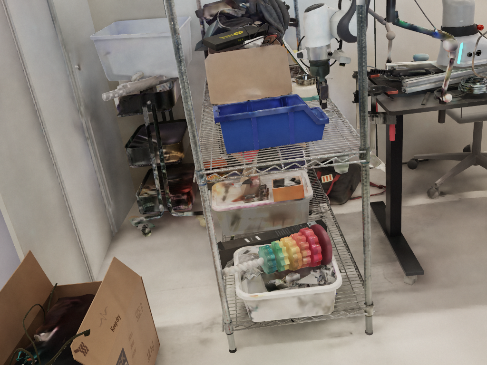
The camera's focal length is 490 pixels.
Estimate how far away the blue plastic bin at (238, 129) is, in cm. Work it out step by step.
Actual size ~ 34.2 cm
Edge pixels: (221, 129), (325, 114)
Apparent size = sqrt((325 - 221)**2 + (129 - 114)**2) = 105 px
Depth = focal length * actual size / apparent size = 490 * 34.2 / 105 = 159.6 cm
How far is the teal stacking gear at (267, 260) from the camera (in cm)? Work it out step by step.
Actual size ~ 9.9 cm
Edge pixels: (263, 246), (271, 273)
Apparent size = sqrt((271 - 263)**2 + (273 - 246)**2) = 28 px
Depth = focal length * actual size / apparent size = 490 * 9.9 / 28 = 173.2 cm
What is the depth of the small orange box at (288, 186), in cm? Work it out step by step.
Actual size ~ 13.3 cm
Edge pixels: (272, 189), (303, 185)
Apparent size = sqrt((303 - 272)**2 + (189 - 185)**2) = 31 px
Depth = focal length * actual size / apparent size = 490 * 13.3 / 31 = 210.2 cm
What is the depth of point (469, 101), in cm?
165.6
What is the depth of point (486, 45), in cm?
181.5
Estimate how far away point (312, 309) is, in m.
1.68
